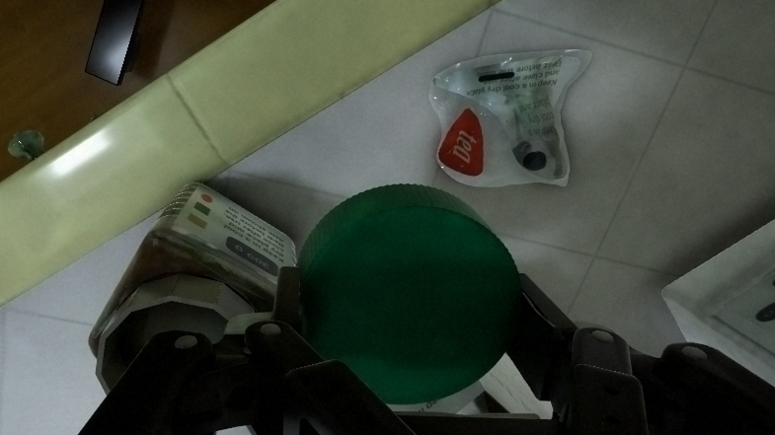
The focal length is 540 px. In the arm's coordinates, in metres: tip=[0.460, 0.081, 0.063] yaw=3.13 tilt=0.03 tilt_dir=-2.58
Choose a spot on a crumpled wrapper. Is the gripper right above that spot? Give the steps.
Crumpled wrapper: at (510, 79)
Going straight down, the gripper lands at: (351, 189)
Error right in the picture ≈ 0.076 m
Error up in the picture ≈ 0.062 m
Picture right, in the arm's axes = (cos(yaw), sin(yaw)) = (cos(3.13), sin(3.13)) = (-1.000, 0.012)
Picture up, in the arm's axes = (-sin(yaw), cos(yaw)) = (-0.012, -1.000)
Move = error right * picture right + error up * picture up = 0.076 * (-1.000, 0.012) + 0.062 * (-0.012, -1.000) = (-0.077, -0.061) m
Goal = tip + move = (0.460, 0.081) + (-0.077, -0.061) = (0.383, 0.020) m
Length of the move = sqrt((-0.077)^2 + (-0.061)^2) = 0.098 m
Lined up (within 0.02 m)? 0.098 >= 0.02, so no
